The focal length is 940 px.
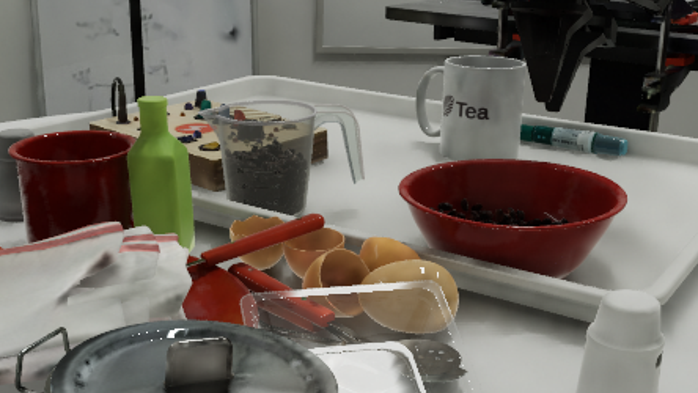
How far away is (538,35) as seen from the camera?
2.398 ft

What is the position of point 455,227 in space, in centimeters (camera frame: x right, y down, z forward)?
(7.1, 2.0, 62.5)

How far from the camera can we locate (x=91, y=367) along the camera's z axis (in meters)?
0.348

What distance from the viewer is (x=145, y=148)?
0.671 meters

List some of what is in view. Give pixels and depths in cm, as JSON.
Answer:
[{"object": "clear jug", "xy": [268, 148], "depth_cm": 74.4}, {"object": "white bottle", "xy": [607, 362], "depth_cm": 46.9}]

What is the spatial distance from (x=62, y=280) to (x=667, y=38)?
803 millimetres

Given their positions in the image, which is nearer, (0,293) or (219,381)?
(219,381)

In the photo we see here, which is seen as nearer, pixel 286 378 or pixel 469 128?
pixel 286 378

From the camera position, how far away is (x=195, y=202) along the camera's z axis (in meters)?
0.746

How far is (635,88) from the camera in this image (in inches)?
46.44

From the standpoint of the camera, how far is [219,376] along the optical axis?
1.141ft

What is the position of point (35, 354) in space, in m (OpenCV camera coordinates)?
(-0.148, 0.075, 0.446)

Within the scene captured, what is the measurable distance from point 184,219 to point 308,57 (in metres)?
1.987

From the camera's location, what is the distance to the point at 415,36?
262.6 cm

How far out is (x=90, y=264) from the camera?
48.5 centimetres

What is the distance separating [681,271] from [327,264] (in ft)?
0.768

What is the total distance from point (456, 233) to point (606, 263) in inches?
5.59

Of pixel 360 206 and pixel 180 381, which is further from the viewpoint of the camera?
pixel 360 206
